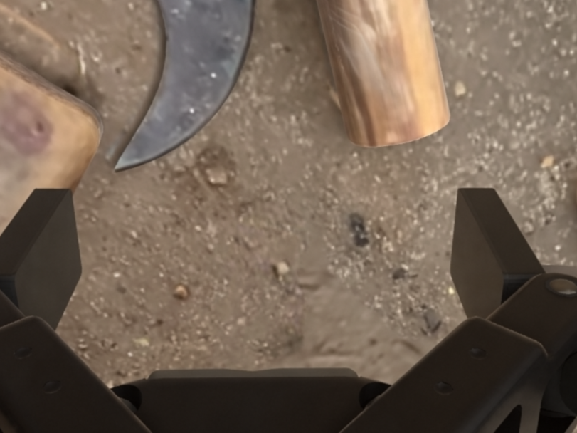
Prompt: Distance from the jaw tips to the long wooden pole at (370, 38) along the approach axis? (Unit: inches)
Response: About 9.9 inches

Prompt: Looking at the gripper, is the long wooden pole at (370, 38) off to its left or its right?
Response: Right

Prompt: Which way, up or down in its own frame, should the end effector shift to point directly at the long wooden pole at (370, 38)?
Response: Down

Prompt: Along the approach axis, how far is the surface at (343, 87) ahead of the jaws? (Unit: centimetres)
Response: About 26.4 centimetres

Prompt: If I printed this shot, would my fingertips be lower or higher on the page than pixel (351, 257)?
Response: Higher

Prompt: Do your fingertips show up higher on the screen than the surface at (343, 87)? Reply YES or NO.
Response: NO

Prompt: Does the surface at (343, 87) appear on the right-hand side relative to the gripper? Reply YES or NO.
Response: YES

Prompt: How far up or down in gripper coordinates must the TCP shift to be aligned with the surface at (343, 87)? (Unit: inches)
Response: Down by 1.9 inches

